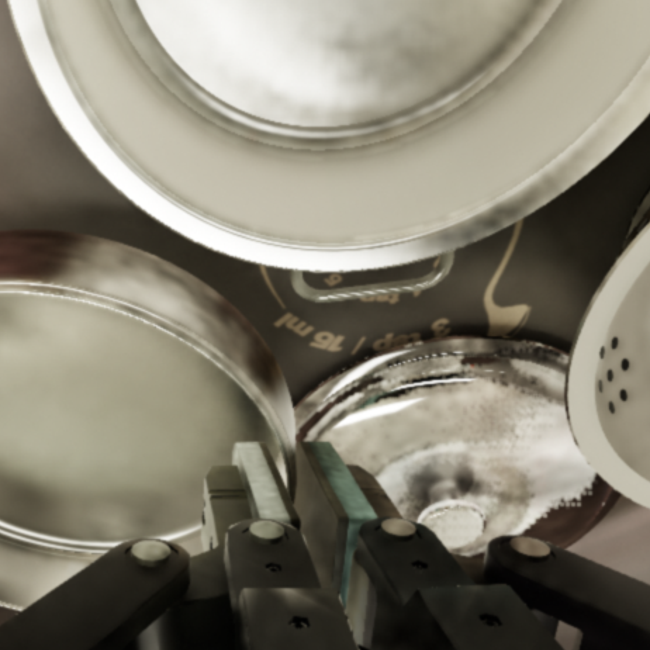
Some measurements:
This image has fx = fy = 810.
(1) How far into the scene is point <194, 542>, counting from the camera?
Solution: roughly 19 cm
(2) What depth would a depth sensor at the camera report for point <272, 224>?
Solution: roughly 15 cm
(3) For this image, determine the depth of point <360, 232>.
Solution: roughly 15 cm
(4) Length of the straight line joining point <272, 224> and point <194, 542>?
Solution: roughly 9 cm
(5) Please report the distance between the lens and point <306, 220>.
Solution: roughly 15 cm
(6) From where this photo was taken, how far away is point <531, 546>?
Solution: roughly 13 cm
